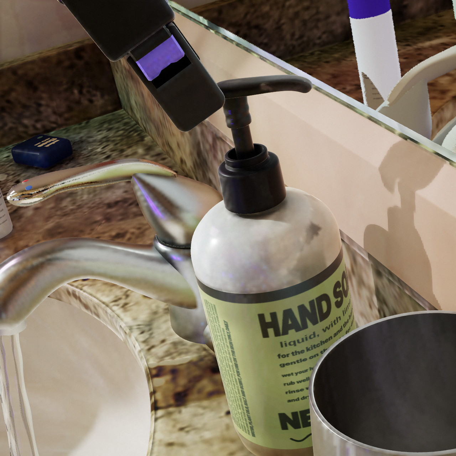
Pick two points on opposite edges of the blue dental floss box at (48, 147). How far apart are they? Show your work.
Actual size ≈ 5.4 cm
Edges: (17, 163), (67, 139)
Size in pixels = √((67 − 17)² + (163 − 139)²) = 55 px
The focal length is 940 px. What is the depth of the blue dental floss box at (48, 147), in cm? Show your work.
Depth = focal length × actual size / size in pixels = 940 × 5.4 / 55 = 92.3 cm
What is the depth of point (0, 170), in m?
0.888
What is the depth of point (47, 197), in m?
0.508
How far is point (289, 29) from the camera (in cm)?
49.1
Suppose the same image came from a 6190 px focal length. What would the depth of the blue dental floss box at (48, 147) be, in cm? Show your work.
Depth = focal length × actual size / size in pixels = 6190 × 5.4 / 55 = 607.7 cm
